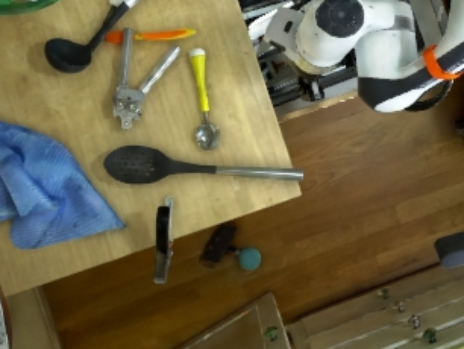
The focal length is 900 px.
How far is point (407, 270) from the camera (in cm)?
254.8
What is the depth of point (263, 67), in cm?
182.9
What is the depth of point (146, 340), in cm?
245.4
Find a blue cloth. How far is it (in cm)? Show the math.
Location: (12, 181)
Endpoints: (23, 127), (59, 242)
Size in pixels = sqrt((59 - 23)**2 + (242 - 127)**2) = 121 px
True size ~ 21.3 cm
Distance from the camera = focal length * true size / size in pixels = 900 * 21.3 / 121 = 158.4 cm
